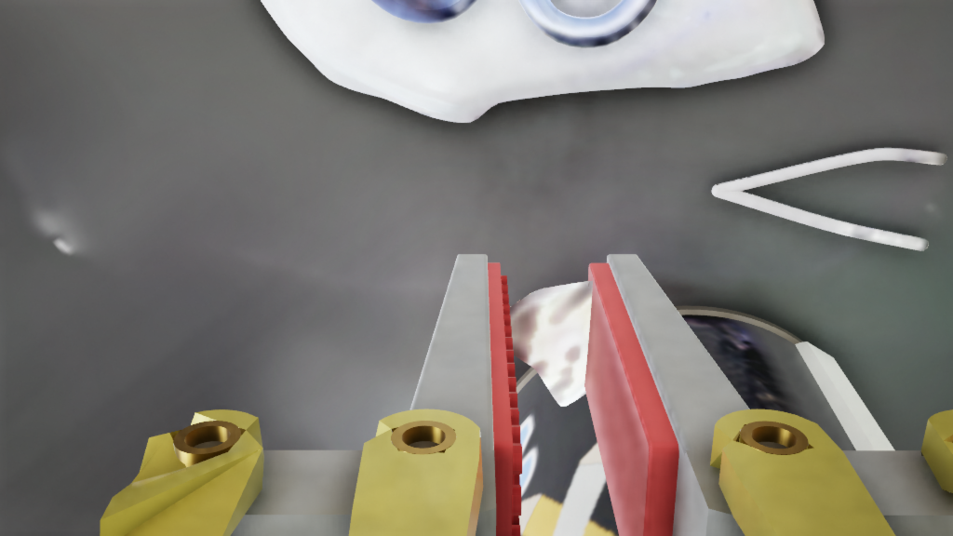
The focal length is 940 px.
* **the blue handled scissors at (584, 31) left-right offset from the fingertips:** right 0.8 cm
* **the blue handled scissors at (584, 31) ahead of fingertips along the gripper's pointing direction:** 3.3 cm
